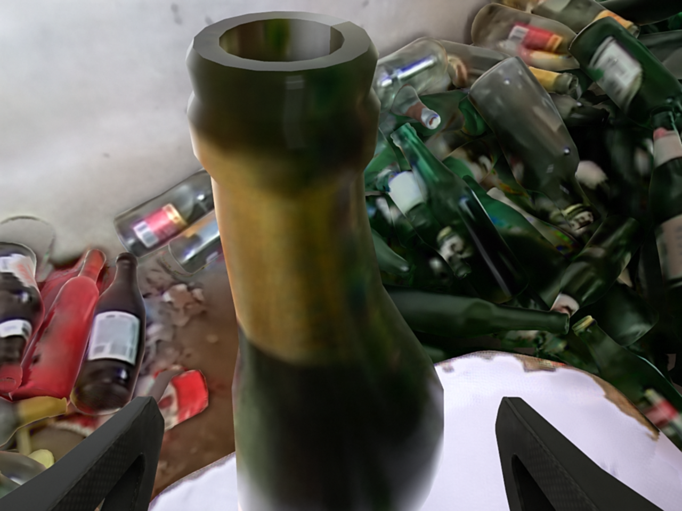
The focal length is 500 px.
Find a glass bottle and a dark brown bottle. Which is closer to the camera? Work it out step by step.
Glass bottle: at (335, 400), depth ~ 10.7 cm
Dark brown bottle: at (103, 392), depth ~ 57.1 cm
Comparison: 10.7 < 57.1
Closer to the camera: glass bottle
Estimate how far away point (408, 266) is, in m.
0.698
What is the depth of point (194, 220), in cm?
77.9
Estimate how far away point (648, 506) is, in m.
0.090
